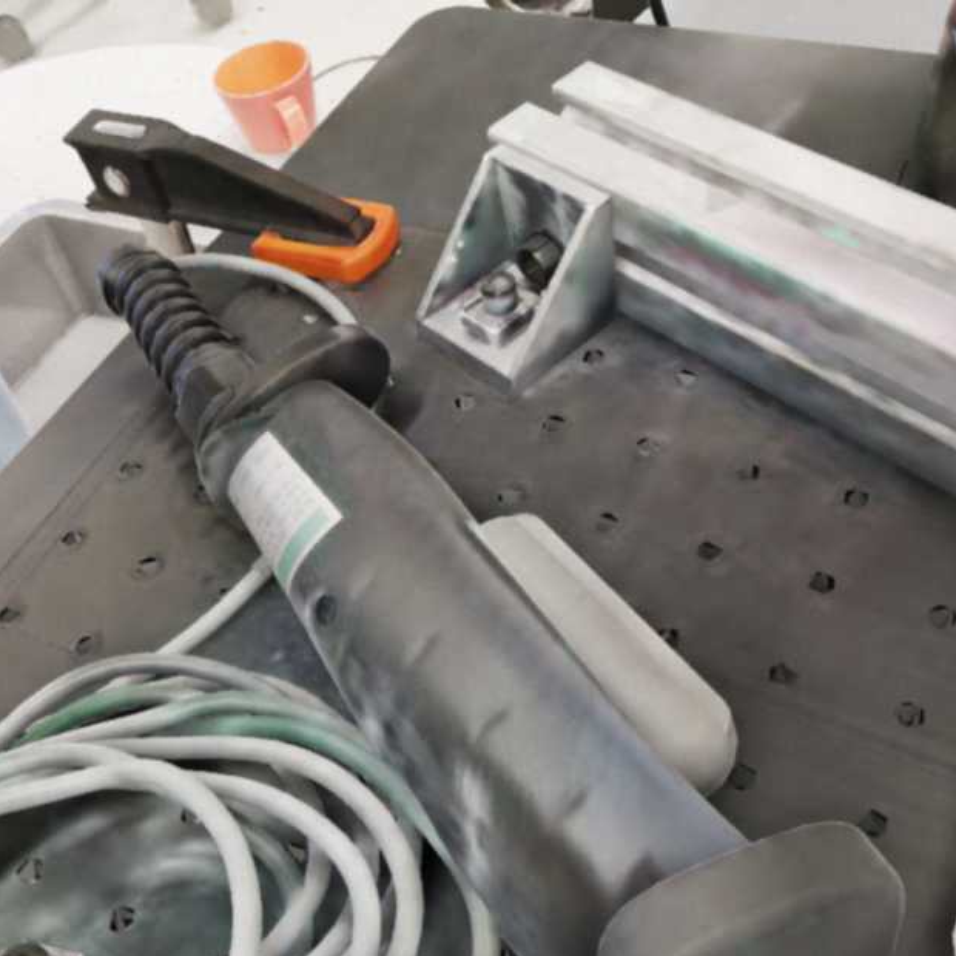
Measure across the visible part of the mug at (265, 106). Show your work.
True span ≈ 6.5 cm
Edge pixels: (257, 43), (271, 153)
Span in the image = √((271 − 257)² + (153 − 43)²) = 111 px
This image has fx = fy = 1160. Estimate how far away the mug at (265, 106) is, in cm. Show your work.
Distance from the camera = focal length × true span / span in the image = 1160 × 6.5 / 111 = 67.9 cm
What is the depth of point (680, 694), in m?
0.202
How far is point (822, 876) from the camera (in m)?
0.165
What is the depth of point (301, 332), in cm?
33.0
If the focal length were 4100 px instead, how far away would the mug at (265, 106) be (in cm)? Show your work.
Distance from the camera = focal length × true span / span in the image = 4100 × 6.5 / 111 = 240.1 cm
